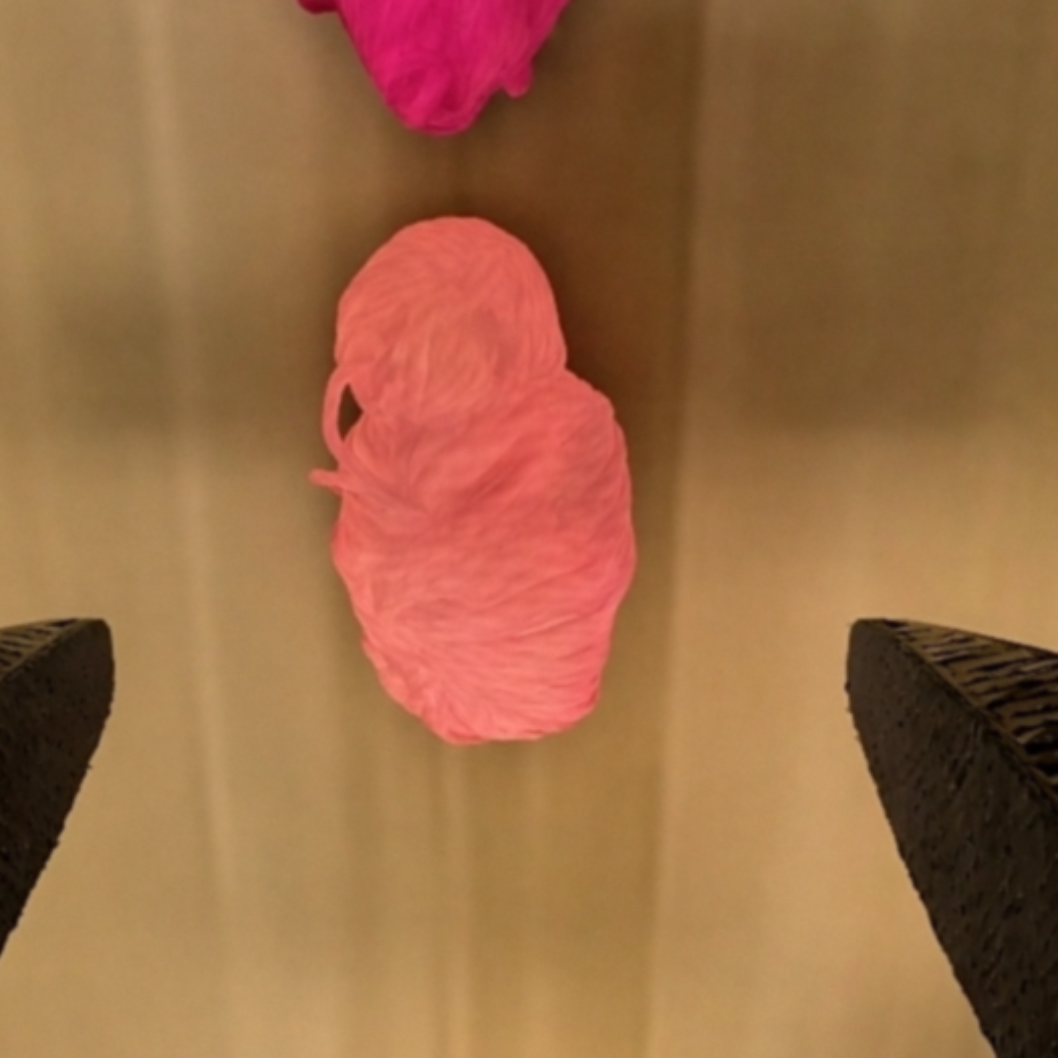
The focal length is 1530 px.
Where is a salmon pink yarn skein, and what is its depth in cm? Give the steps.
Location: (432, 563)
Endpoints: (400, 232), (548, 733)
Apparent span = √((548 - 400)² + (733 - 232)²) = 522 px
Actual span ≈ 8.5 cm
Depth = focal length × actual span / apparent span = 1530 × 8.5 / 522 = 24.9 cm
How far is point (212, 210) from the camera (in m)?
0.256
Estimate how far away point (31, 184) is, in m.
0.255
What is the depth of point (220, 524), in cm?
28.1
